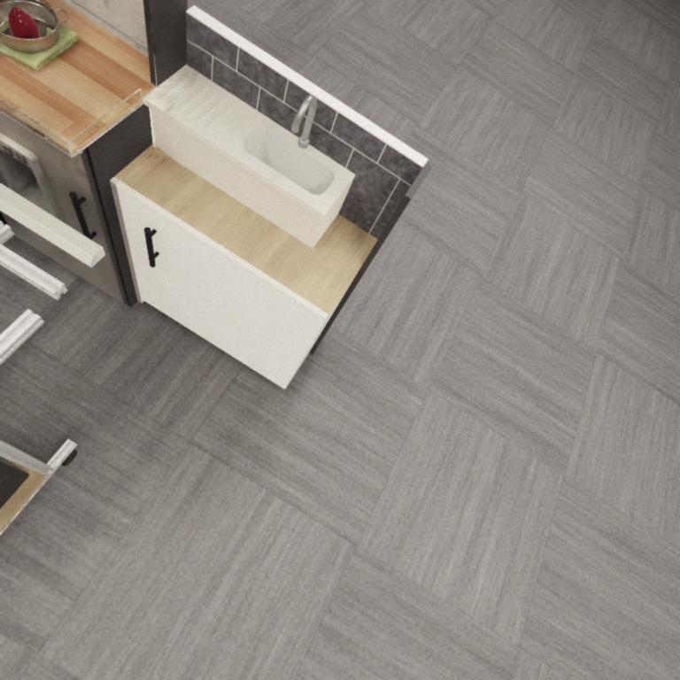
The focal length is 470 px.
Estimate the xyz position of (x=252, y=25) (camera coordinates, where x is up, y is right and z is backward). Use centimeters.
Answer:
(124.1, -34.4, -183.5)

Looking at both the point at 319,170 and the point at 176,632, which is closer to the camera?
the point at 319,170

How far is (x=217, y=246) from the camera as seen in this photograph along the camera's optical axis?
0.86 meters

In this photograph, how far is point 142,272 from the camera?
1105mm

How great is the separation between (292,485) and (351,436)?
209 millimetres

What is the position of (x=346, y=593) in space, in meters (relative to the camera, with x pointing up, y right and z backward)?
(-0.621, 0.016, -1.140)

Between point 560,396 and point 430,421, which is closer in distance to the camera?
point 430,421

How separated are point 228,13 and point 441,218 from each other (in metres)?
1.16

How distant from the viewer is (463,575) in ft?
4.06

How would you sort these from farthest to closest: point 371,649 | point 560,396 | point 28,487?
point 560,396, point 371,649, point 28,487

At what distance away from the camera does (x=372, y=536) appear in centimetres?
121.0

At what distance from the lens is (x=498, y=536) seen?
1.31 meters

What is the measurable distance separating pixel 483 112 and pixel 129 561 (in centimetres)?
210.2

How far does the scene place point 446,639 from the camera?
3.816 feet

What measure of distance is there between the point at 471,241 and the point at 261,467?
1.10 metres

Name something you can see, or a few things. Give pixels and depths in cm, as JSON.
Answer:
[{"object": "green cloth", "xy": [31, 59], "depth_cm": 75.1}, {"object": "white cabinet", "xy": [288, 323], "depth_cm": 95.4}]

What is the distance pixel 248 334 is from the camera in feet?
3.58

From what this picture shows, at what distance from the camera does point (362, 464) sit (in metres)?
1.28
